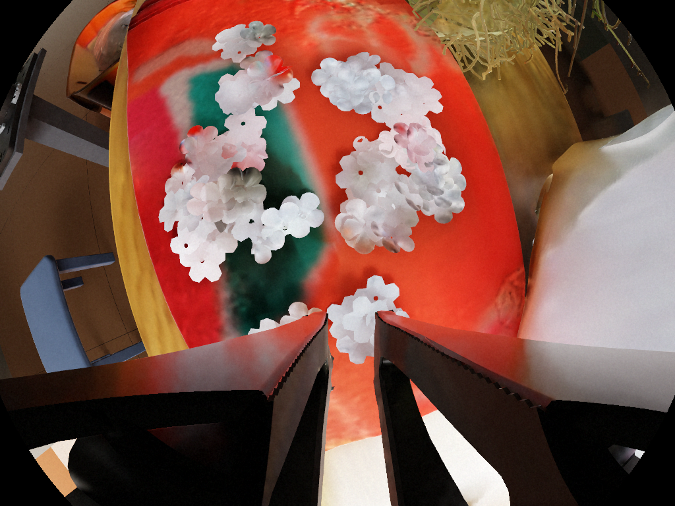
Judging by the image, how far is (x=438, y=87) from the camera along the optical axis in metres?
0.117

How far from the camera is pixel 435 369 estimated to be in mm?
26

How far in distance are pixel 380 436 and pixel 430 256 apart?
0.411 feet

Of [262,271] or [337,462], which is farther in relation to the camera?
[337,462]

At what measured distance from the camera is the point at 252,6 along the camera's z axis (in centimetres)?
10.8

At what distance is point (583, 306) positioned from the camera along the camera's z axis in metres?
0.060

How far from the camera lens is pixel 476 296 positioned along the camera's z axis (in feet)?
0.400

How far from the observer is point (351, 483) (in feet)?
0.456

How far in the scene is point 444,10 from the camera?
92 millimetres

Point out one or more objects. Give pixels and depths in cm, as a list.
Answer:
- stool (65, 335): 28.1 cm

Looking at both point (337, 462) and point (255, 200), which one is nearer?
point (255, 200)

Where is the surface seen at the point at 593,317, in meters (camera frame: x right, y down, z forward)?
(0.087, 0.022, 0.052)

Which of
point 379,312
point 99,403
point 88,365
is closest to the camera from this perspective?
point 99,403

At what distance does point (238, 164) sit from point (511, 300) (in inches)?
6.62

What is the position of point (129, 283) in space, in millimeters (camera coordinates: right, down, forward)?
(-136, 20, 125)

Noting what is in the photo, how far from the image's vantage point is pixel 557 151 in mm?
140

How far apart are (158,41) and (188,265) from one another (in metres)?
0.169

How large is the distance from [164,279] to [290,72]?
0.404 ft
